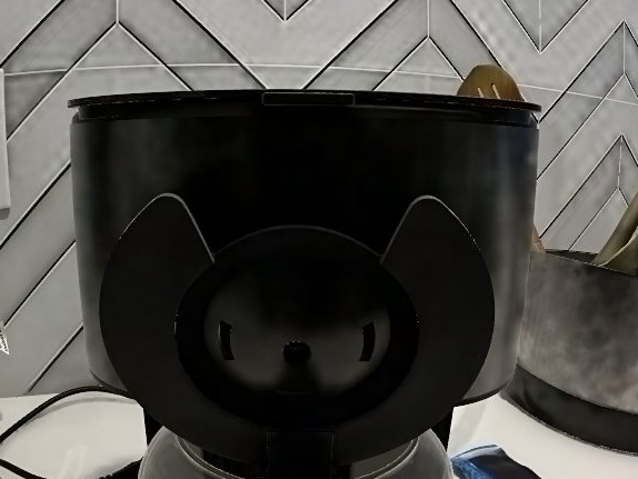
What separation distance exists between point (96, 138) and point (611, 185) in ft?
2.290

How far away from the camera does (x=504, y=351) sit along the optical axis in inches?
6.24

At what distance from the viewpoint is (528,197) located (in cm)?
15.4

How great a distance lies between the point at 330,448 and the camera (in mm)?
149

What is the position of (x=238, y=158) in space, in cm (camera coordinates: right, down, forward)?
(-1.9, -1.9, 13.6)

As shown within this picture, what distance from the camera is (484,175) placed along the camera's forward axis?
0.462 feet

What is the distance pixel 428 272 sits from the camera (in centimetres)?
12.2

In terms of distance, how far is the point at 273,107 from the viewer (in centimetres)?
13.5

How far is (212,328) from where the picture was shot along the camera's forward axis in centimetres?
13.0

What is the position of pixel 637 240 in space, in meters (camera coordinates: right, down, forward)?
(0.258, -0.004, 0.425)

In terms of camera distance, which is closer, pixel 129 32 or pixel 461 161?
pixel 461 161

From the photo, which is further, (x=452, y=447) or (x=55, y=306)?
(x=55, y=306)

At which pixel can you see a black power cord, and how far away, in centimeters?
(127, 478), 35.3 centimeters

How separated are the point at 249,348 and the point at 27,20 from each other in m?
0.434

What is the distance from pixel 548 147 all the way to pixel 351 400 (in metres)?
0.576

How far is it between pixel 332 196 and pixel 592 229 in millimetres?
648

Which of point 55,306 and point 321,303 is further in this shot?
point 55,306

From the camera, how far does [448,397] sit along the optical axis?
0.463 ft
